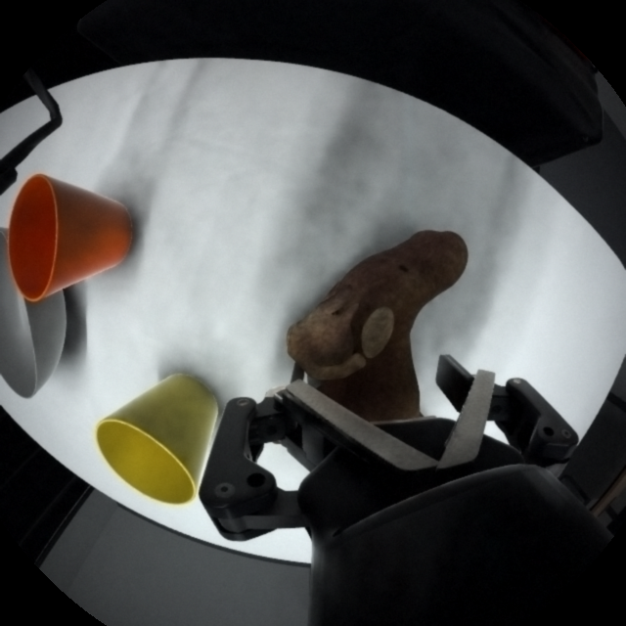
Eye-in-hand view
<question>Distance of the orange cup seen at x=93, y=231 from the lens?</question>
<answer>About 11.1 cm.</answer>
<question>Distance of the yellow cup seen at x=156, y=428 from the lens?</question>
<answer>About 11.5 cm.</answer>
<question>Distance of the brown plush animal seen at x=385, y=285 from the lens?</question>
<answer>About 11.9 cm.</answer>
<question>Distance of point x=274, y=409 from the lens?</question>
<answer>About 11.0 cm.</answer>
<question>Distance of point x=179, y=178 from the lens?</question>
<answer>About 15.2 cm.</answer>
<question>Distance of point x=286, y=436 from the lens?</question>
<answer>About 10.9 cm.</answer>
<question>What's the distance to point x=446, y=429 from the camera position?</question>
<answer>About 8.4 cm.</answer>
